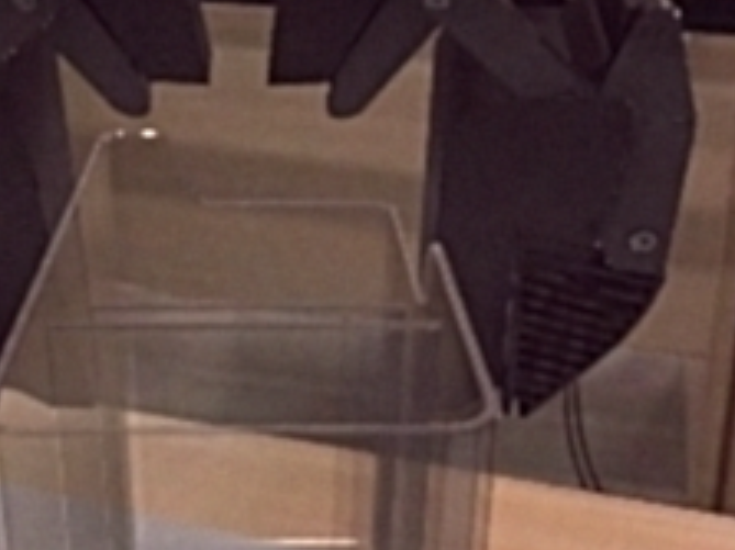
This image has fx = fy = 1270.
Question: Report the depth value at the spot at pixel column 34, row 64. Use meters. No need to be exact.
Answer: 0.20m

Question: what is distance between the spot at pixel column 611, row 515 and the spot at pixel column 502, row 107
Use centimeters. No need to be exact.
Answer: 32cm

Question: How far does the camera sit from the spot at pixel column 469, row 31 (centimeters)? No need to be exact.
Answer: 17cm

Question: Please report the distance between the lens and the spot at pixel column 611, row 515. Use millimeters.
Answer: 477mm

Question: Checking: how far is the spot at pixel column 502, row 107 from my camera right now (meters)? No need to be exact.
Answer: 0.18m

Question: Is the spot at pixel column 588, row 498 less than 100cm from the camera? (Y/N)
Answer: Y

